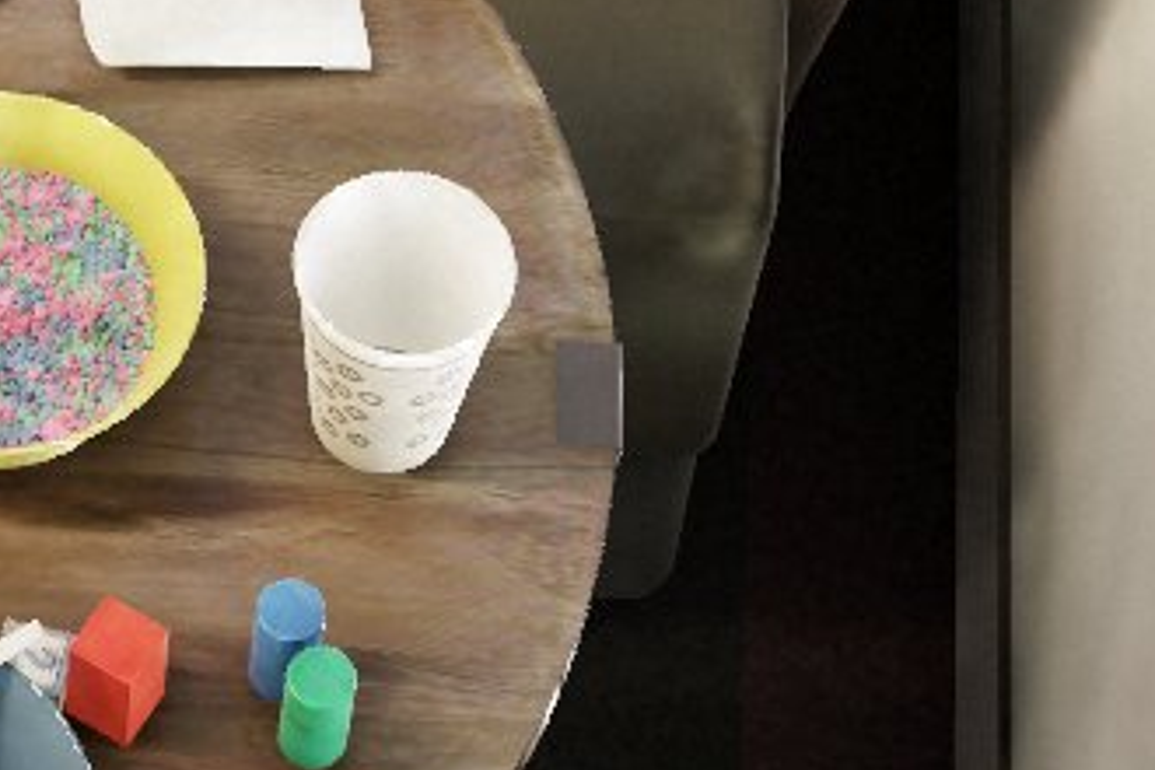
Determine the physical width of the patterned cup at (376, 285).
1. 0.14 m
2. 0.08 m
2

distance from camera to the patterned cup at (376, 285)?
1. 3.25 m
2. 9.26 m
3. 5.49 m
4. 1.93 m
4

